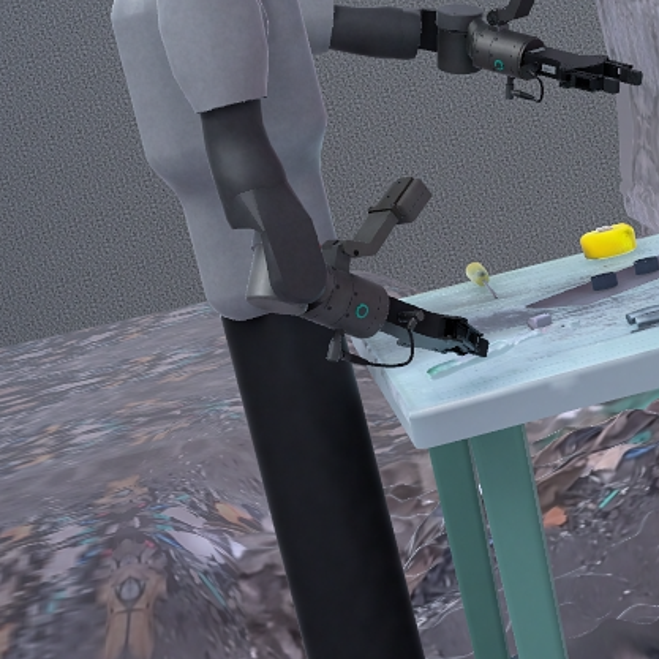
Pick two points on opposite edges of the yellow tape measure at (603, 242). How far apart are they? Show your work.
Real size ~ 6.7 cm
Opposite edges: (581, 248), (635, 235)
Size in pixels = sqrt((635 - 581)**2 + (248 - 235)**2) = 56 px
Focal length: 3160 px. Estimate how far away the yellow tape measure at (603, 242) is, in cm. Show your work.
Depth = focal length * real size / size in pixels = 3160 * 6.7 / 56 = 378.1 cm
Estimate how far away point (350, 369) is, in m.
3.520
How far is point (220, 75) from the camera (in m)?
2.922
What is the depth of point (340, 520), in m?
3.499
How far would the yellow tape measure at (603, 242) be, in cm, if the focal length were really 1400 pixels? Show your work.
Depth = focal length * real size / size in pixels = 1400 * 6.7 / 56 = 167.5 cm
